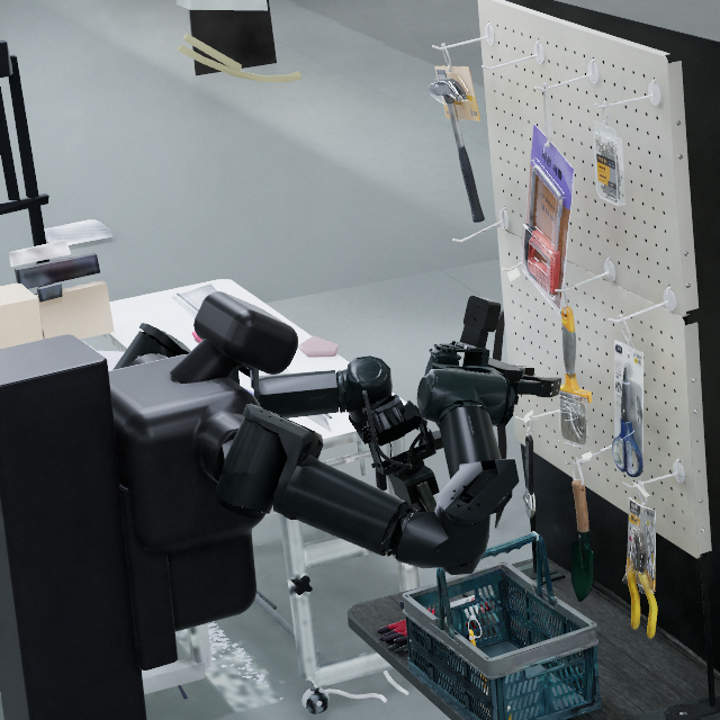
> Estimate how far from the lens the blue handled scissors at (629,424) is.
approximately 3.43 meters
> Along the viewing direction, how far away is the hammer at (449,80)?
approximately 3.71 meters
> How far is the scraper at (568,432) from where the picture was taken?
approximately 3.61 meters
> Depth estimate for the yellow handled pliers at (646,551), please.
approximately 3.51 meters
